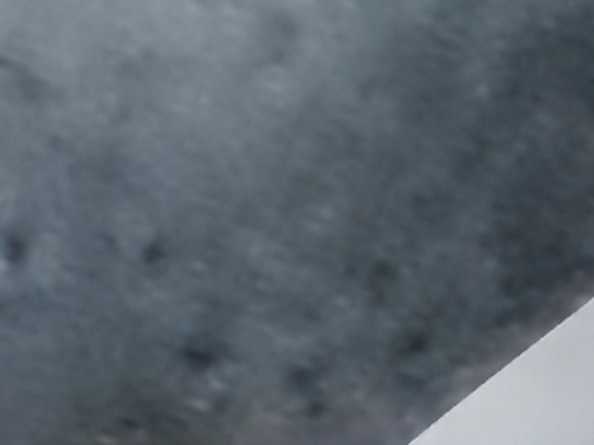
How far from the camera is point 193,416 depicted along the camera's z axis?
22.0cm

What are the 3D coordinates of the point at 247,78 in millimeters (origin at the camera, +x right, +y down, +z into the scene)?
(-7, -20, 214)

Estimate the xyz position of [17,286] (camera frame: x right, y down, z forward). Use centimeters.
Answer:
(-4.0, 0.9, 21.5)

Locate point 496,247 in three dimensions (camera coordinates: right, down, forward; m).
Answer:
(0.029, 0.004, 0.221)

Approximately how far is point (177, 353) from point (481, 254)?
47mm

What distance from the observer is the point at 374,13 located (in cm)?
21.5

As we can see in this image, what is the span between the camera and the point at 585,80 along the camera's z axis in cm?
21.9

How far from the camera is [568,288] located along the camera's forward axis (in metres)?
0.223

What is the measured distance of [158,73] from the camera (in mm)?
213

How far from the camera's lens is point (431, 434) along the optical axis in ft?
0.731

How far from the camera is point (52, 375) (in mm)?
218

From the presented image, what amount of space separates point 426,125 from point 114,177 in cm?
4.5

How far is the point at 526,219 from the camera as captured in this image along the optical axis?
0.725 feet

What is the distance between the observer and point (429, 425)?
8.82 inches

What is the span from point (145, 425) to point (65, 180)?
38 millimetres
